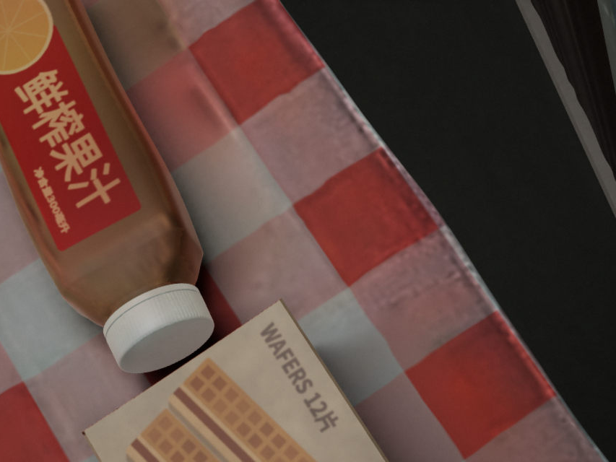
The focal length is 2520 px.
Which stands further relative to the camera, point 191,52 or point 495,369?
point 191,52

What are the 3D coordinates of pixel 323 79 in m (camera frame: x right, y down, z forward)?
(0.006, -0.058, 0.965)

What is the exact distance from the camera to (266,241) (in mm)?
950

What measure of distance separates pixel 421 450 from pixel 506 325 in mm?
55

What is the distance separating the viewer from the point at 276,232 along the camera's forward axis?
950mm

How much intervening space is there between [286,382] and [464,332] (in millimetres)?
82

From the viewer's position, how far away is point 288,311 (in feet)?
2.896

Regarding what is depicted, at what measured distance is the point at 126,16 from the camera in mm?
994

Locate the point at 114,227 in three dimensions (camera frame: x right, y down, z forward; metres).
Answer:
(-0.071, -0.001, 0.918)

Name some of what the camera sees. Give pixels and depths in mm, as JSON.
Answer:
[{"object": "brown juice bottle", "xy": [69, 196], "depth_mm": 925}]

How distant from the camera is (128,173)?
92.3 centimetres

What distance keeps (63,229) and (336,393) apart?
0.126 m

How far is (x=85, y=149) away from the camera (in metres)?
0.930

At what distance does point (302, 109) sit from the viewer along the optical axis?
96.2 cm

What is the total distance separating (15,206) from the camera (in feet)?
3.205

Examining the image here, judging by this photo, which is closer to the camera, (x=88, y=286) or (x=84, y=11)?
(x=88, y=286)

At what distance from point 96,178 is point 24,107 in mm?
43
